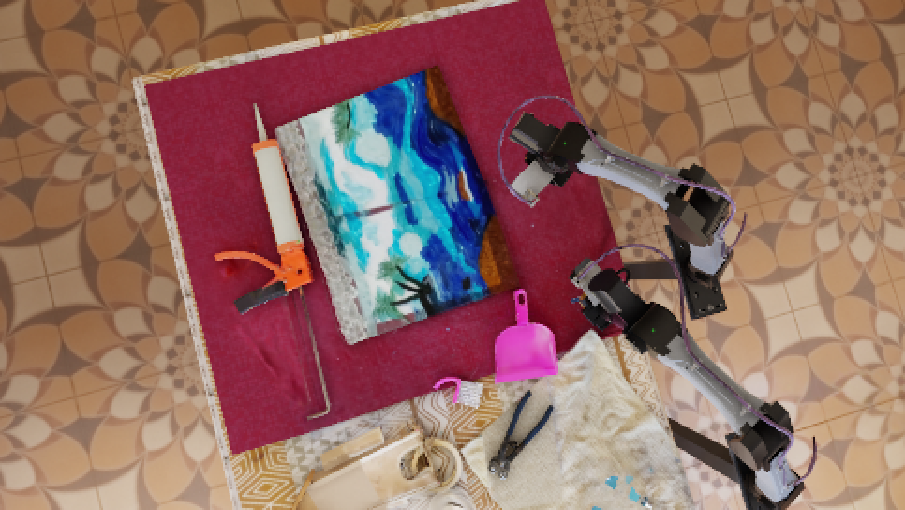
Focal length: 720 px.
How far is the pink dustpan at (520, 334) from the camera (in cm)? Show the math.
Physical size ~ 18.0 cm
Endpoints: (515, 293), (527, 378)
Size in pixels = sqrt((527 - 515)**2 + (378 - 293)**2) = 86 px
Distance = focal length * physical size / size in pixels = 720 * 18.0 / 86 = 150.7 cm
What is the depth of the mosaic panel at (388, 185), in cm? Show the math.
Physical size ~ 48.3 cm
Endpoints: (358, 95), (433, 314)
Size in pixels = sqrt((433 - 358)**2 + (314 - 95)**2) = 231 px
Distance = focal length * physical size / size in pixels = 720 * 48.3 / 231 = 150.5 cm
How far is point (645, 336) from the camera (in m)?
1.218
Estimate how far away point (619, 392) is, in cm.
150.9
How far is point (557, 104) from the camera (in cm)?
156.5
